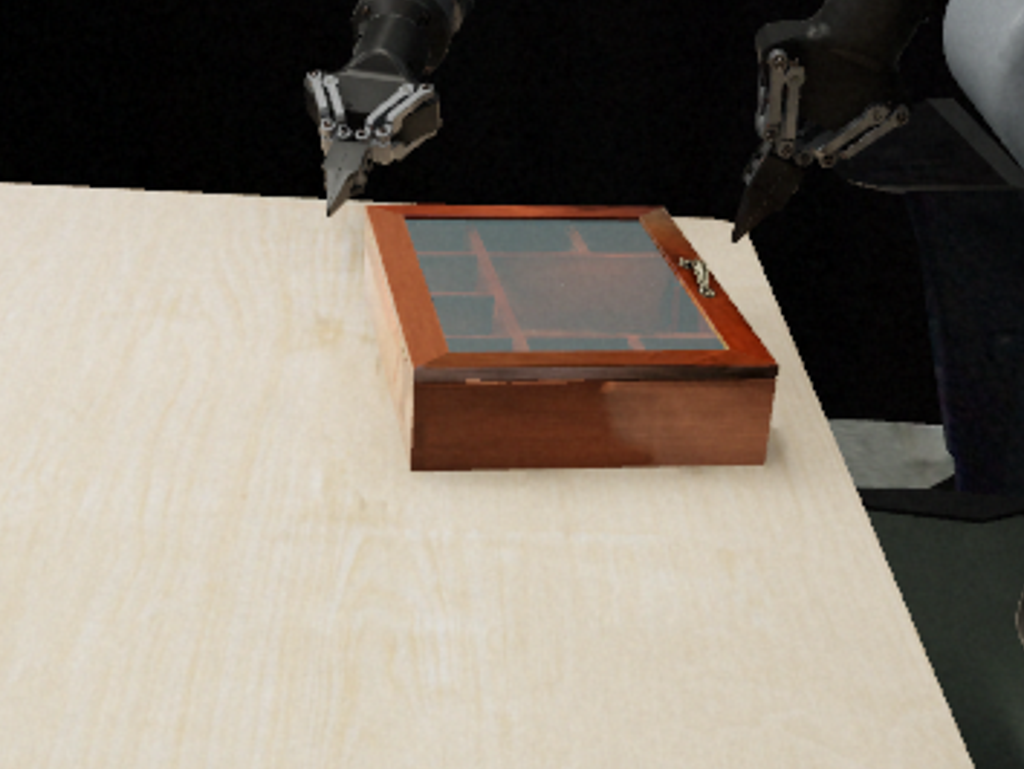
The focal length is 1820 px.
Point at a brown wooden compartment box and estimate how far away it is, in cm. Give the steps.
Pixel: (519, 342)
Opposite edges: (376, 338), (757, 338)
Size in pixels = 757 - 376 = 381 px
Actual size ≈ 22.0 cm
Depth = focal length · actual size / size in pixels = 1820 · 22.0 / 381 = 105.1 cm
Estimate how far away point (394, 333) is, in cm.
100.1
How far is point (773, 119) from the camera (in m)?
0.979
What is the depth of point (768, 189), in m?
1.016
